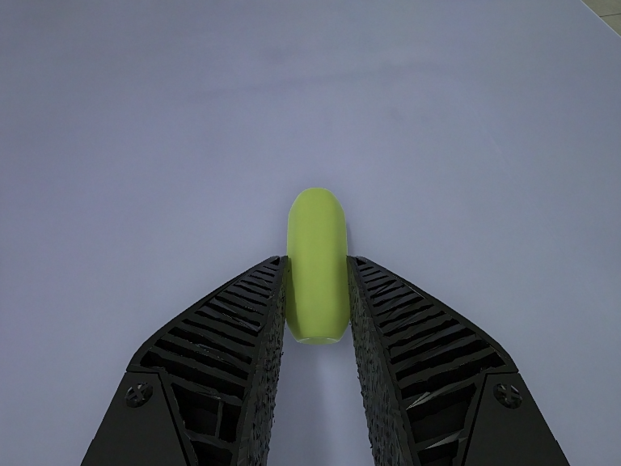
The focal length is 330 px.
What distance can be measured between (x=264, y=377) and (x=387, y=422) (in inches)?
0.98

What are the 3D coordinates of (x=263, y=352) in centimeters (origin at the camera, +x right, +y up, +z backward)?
(-1.0, -2.4, -6.7)

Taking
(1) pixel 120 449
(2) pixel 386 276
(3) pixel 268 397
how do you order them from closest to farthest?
(1) pixel 120 449, (3) pixel 268 397, (2) pixel 386 276

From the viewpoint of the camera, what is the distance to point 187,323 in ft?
0.25

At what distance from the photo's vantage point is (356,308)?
0.296ft

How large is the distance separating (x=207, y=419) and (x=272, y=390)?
2.0 centimetres

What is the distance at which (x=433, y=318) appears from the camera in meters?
0.08

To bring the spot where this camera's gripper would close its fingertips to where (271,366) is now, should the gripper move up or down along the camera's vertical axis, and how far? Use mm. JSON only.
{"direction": "down", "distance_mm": 20}

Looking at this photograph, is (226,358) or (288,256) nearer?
(226,358)

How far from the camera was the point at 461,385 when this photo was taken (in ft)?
0.20

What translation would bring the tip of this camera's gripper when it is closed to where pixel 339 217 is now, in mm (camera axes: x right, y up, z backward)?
(8, 16, -2)

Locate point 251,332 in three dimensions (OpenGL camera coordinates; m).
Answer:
(-0.013, -0.022, -0.073)

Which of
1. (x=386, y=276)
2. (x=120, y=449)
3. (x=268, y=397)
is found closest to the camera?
(x=120, y=449)

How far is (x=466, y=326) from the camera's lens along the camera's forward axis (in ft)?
0.24

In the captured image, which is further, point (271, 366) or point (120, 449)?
point (271, 366)

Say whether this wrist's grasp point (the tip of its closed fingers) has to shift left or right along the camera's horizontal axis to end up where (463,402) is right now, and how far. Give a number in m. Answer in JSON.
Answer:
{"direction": "right", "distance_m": 0.028}

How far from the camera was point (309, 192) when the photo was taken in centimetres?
11.5

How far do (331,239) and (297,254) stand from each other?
12 mm

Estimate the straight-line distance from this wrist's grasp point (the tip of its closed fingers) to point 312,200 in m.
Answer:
0.02

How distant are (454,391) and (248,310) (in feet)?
0.15

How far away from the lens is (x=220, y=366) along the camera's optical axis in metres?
0.07

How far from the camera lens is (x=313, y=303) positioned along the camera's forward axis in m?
0.10

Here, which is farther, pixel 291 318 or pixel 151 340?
pixel 291 318

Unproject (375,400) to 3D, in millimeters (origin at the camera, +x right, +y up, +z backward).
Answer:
(14, -36, -70)

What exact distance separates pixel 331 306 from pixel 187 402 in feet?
0.15

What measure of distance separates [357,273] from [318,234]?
2.0 cm

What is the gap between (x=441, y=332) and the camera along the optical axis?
0.07 m
